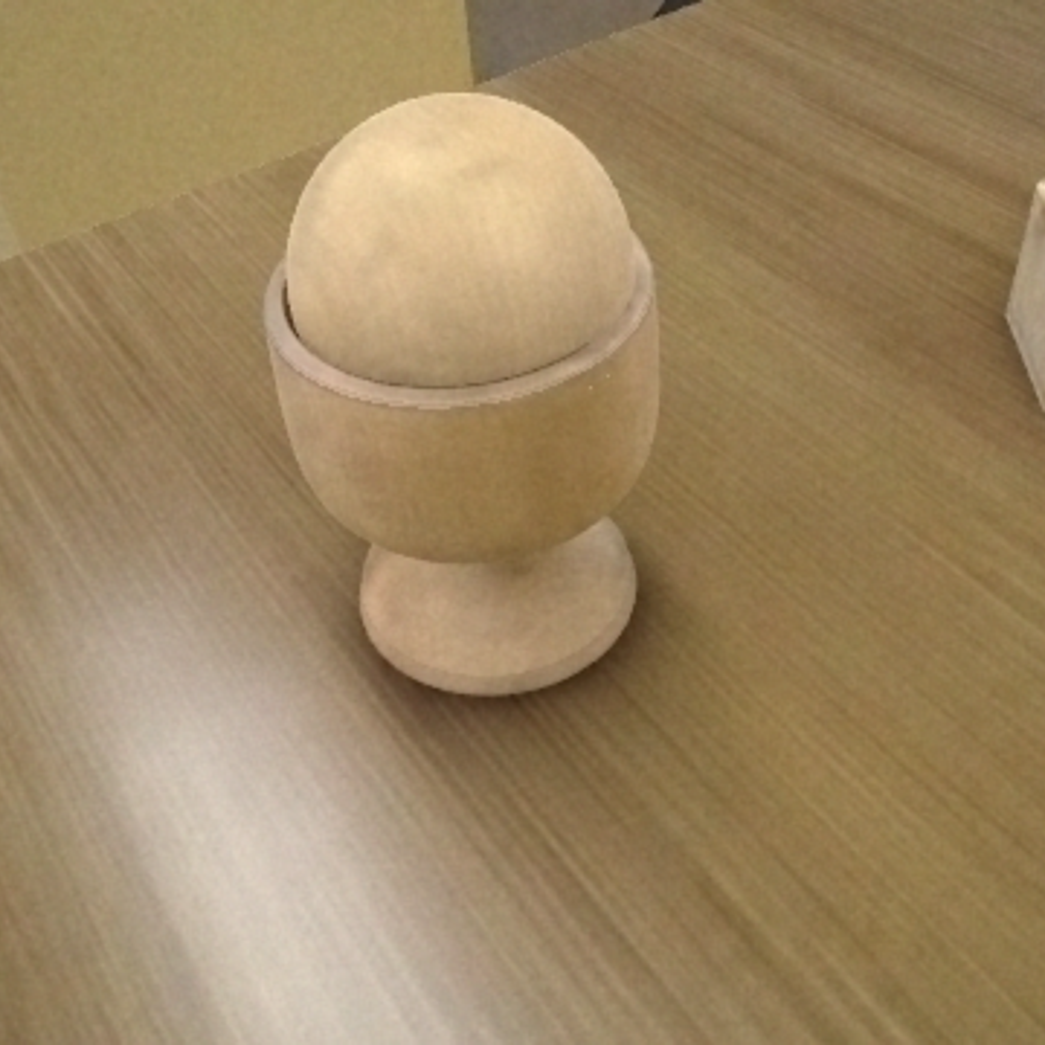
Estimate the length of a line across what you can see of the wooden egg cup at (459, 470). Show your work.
Actual size ≈ 4.2 cm
Edges: (307, 482), (647, 456)
Size in pixels = sqrt((647 - 307)^2 + (482 - 456)^2) = 341 px
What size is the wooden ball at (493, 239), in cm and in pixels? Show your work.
Actual size ≈ 3.9 cm
Edges: (288, 239), (632, 239)
Size in pixels = 632 - 288 = 344 px
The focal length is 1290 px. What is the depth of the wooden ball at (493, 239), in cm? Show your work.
Distance from the camera = focal length * actual size / size in pixels = 1290 * 3.9 / 344 = 14.6 cm
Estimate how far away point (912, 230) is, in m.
0.26
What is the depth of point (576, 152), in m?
0.15
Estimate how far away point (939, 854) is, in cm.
16.1
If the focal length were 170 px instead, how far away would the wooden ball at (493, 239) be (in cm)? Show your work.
Distance from the camera = focal length * actual size / size in pixels = 170 * 3.9 / 344 = 1.9 cm
